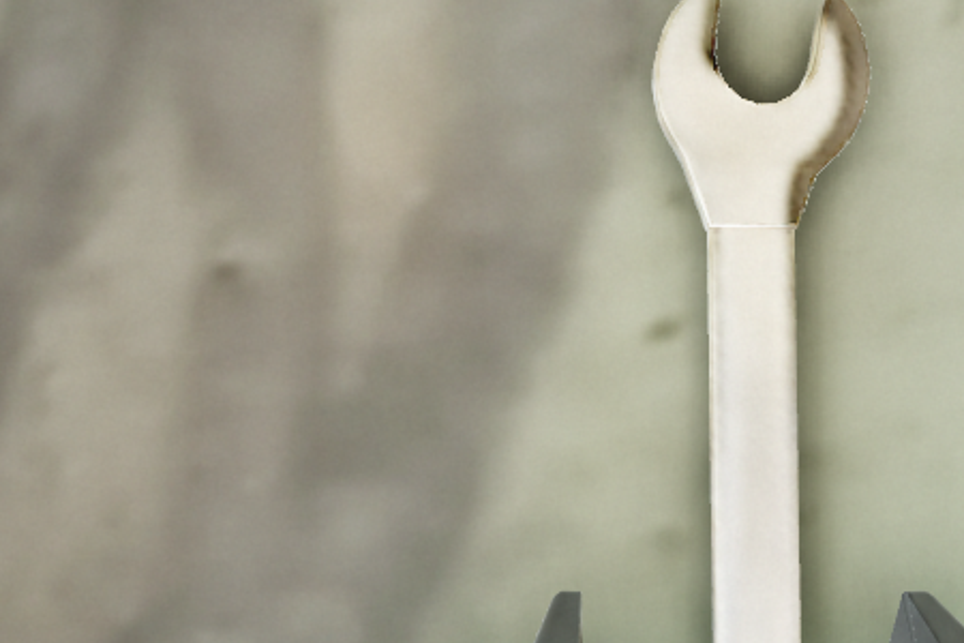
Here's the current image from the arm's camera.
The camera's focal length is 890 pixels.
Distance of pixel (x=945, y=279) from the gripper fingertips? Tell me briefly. Pixel (x=945, y=279) sits 62 millimetres from the gripper's fingertips.
